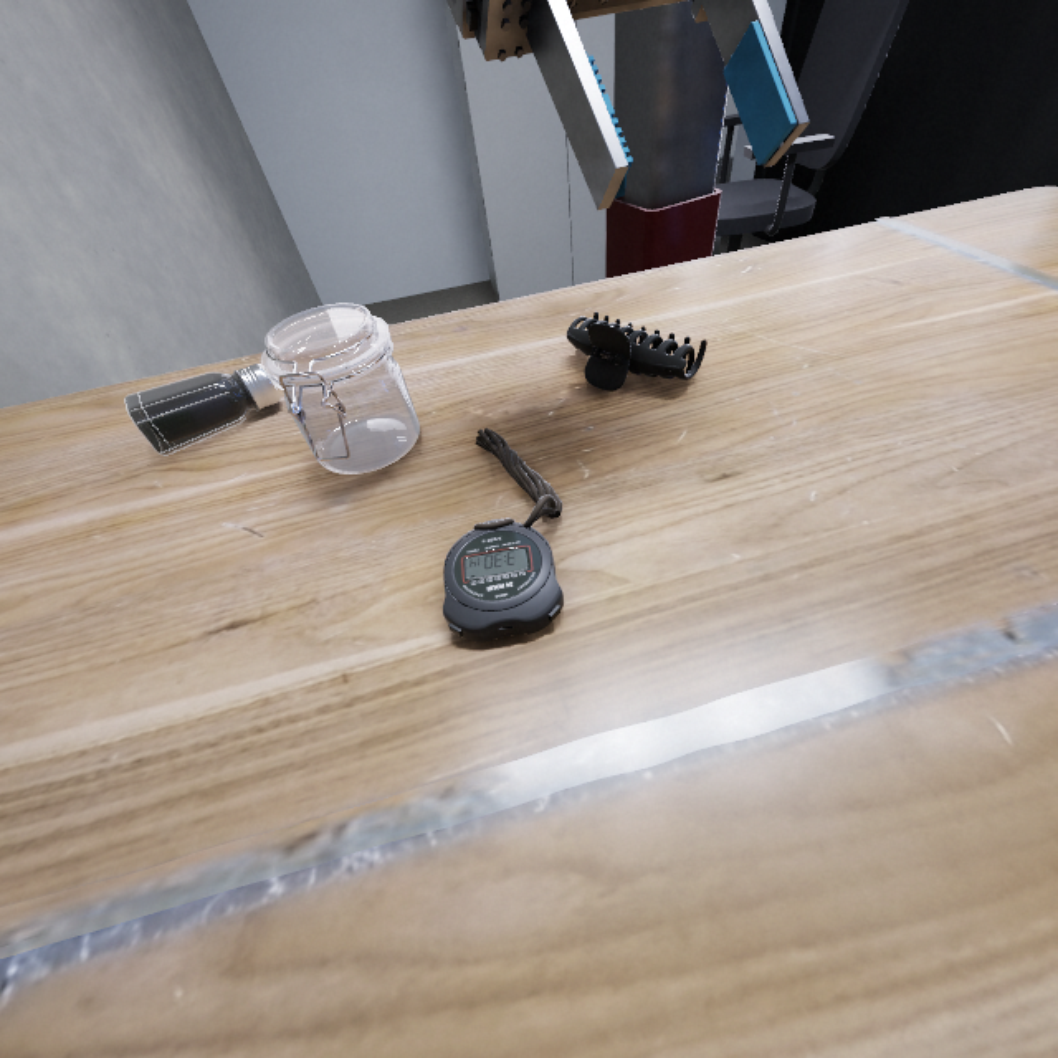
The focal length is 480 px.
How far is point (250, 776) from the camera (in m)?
0.203
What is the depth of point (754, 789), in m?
0.178
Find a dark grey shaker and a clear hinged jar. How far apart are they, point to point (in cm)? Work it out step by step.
Dark grey shaker: pixel (171, 417), depth ≈ 36.0 cm
Clear hinged jar: pixel (319, 347), depth ≈ 27.3 cm
Offset across the image ≈ 15.2 cm
Depth offset = 36.0 - 27.3 = 8.7 cm
Distance = √(offset across the image² + depth offset²) = √(15.2² + 8.7²) = 17.5 cm
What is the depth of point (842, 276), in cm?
45.5
